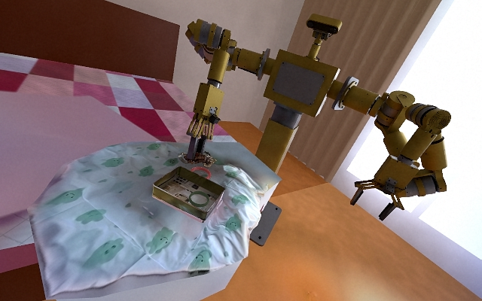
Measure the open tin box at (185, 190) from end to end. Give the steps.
True span ≈ 21.4 cm
Opposite edges: (159, 178), (216, 206)
Span in the image = sqrt((216 - 159)^2 + (206 - 178)^2) = 64 px
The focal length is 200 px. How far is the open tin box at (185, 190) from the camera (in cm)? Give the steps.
Distance = focal length * true span / span in the image = 200 * 21.4 / 64 = 66.9 cm
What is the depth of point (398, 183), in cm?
66.7
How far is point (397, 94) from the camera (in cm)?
85.6
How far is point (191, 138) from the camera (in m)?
0.643
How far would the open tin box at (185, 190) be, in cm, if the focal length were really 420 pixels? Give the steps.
Distance = focal length * true span / span in the image = 420 * 21.4 / 64 = 140.4 cm
